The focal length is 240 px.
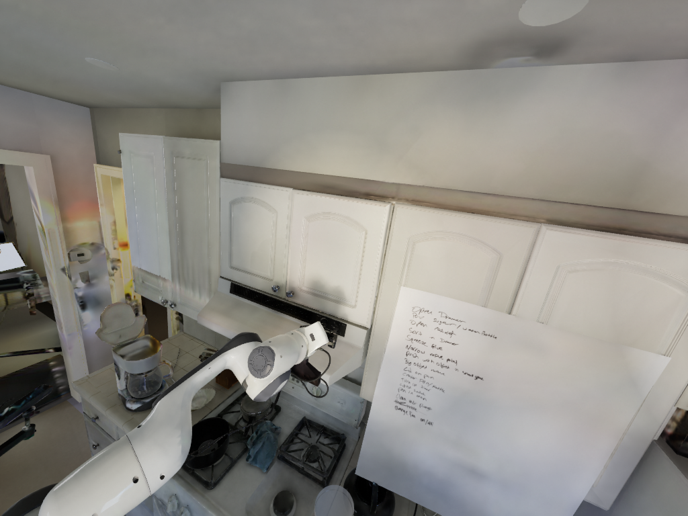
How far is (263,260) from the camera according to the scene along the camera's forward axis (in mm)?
1035

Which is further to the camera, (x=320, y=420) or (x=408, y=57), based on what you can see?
(x=320, y=420)

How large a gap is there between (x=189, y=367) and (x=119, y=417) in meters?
0.40

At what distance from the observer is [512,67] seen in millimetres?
600

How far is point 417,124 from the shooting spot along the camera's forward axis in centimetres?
71.0

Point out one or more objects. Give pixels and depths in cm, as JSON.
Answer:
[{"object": "cabinet door", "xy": [350, 267], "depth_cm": 86.6}, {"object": "cupboard door", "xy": [193, 224], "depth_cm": 117.7}, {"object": "white coffee maker", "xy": [148, 351], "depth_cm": 136.5}]

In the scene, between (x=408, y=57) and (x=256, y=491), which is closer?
(x=408, y=57)

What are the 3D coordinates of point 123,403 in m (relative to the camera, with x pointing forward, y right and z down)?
(1.282, -1.152, 0.762)

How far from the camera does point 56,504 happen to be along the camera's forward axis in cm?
34.6

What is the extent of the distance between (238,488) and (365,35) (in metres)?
1.61

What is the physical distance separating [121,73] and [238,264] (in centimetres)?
91.7

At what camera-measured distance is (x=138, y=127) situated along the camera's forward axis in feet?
5.52

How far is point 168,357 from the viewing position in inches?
64.93

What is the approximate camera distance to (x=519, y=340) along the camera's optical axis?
0.70 m

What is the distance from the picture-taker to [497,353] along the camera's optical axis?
72.4 cm

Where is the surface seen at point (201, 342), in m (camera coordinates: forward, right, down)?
(1.833, -1.063, 0.636)

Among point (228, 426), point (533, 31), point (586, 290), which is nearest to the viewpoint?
point (533, 31)

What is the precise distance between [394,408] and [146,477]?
71.6cm
